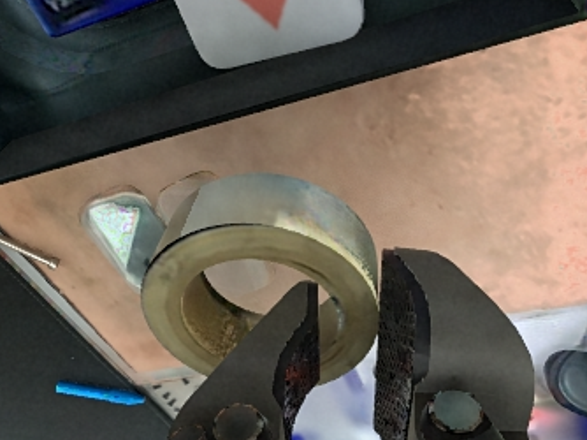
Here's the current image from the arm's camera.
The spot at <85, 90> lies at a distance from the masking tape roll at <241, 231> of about 0.089 m.
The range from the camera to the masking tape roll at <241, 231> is 0.109 m.
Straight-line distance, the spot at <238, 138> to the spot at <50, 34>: 0.080 m.
